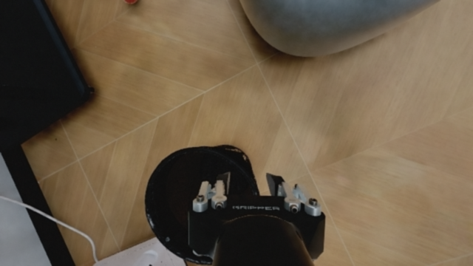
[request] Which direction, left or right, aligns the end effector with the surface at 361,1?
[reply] Right
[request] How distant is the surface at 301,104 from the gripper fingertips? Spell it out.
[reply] Three hundred eighty-nine millimetres
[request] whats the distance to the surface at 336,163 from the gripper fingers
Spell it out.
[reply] Four hundred twenty-eight millimetres
